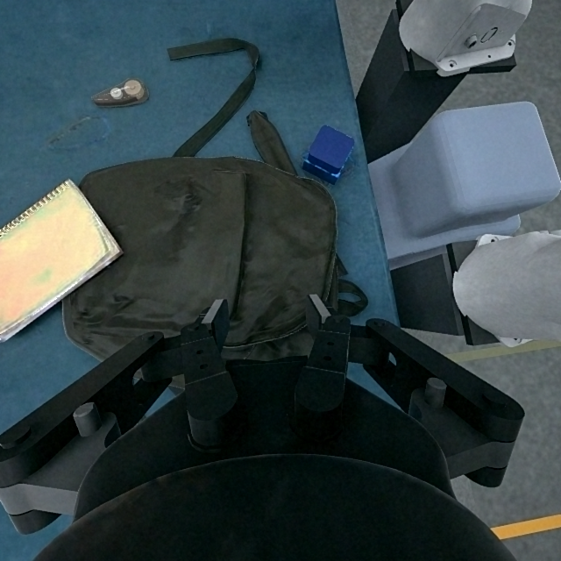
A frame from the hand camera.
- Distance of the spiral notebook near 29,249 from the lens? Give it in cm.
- 34 cm
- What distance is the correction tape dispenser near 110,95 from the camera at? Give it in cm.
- 38 cm
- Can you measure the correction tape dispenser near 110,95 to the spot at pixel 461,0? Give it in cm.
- 58 cm
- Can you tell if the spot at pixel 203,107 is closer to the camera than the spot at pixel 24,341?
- no
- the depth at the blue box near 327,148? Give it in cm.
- 36 cm
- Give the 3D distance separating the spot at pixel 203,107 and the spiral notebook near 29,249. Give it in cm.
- 36 cm
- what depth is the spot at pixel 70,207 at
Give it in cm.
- 34 cm
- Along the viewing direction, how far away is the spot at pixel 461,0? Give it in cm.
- 35 cm
